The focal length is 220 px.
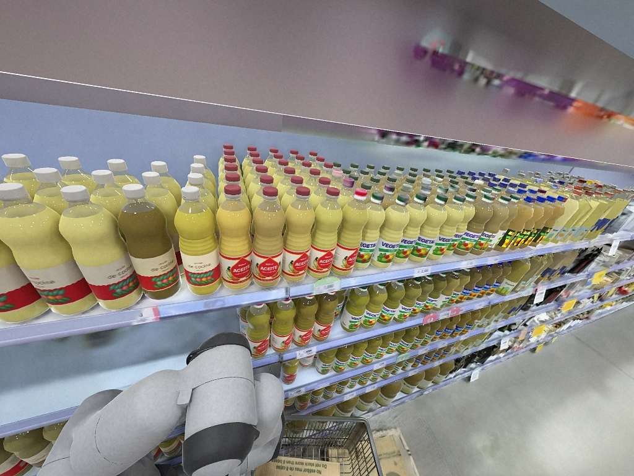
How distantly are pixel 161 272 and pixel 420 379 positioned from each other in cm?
182.7

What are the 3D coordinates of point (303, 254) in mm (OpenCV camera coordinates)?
(-37, 43, 577)

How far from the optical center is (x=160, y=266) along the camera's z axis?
1.531ft

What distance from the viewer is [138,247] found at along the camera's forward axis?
43.0 centimetres

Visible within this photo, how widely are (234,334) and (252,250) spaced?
0.20m

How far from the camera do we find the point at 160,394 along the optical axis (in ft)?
1.13

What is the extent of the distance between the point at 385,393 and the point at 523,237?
51.37 inches

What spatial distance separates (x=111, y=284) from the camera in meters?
0.44

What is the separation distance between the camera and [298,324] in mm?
771

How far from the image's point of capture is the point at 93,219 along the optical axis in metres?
0.38

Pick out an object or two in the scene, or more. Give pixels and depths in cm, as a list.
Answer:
- metal shopping cart (354,439): 103.0 cm
- red cap oil bottle (272,220): 49.0 cm
- white cap oil bottle (160,249): 45.2 cm

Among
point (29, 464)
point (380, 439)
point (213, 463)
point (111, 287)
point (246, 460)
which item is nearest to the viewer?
point (213, 463)

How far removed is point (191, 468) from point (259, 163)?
654 millimetres

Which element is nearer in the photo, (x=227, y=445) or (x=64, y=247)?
(x=227, y=445)

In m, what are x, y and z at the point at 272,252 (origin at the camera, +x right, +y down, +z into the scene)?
(-0.109, 0.035, 0.533)

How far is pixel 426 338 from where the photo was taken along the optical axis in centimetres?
129.0

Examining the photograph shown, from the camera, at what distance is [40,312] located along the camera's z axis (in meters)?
0.44

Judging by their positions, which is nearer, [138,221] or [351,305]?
[138,221]
